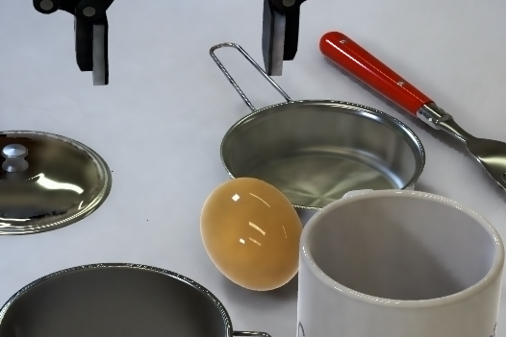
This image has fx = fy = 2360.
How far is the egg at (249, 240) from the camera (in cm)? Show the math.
Real size ≈ 5.2 cm
Endpoints: (245, 287), (255, 178)
Size in pixels = √((255 − 245)² + (287 − 178)²) = 109 px
Distance from the camera = focal length × real size ÷ size in pixels = 2360 × 5.2 ÷ 109 = 112.6 cm
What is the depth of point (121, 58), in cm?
125.5
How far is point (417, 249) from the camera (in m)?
0.992
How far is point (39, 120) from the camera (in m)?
1.200
